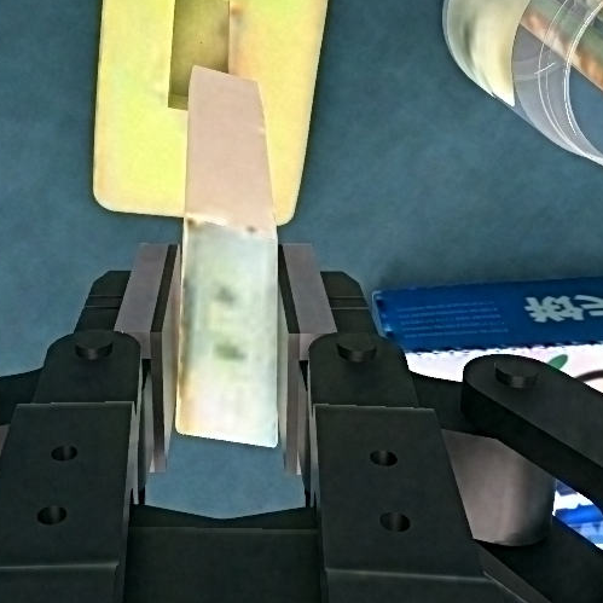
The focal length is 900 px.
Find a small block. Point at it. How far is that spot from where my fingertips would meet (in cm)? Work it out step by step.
Where the fingertips would meet: at (225, 312), depth ≈ 15.2 cm
Small block: at (221, 226), depth ≈ 13.5 cm
Forward = object depth − fingertip depth = 13.5 − 15.2 = -1.7 cm
Right of the fingertips ≈ -0.1 cm
Down from the fingertips ≈ -1.5 cm
Distance = √(forward² + right² + down²) = √((-1.7)² + (-0.1)² + (-1.5)²) = 2.3 cm
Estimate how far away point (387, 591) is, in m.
0.06
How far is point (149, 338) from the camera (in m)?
0.12
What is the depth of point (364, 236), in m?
0.34
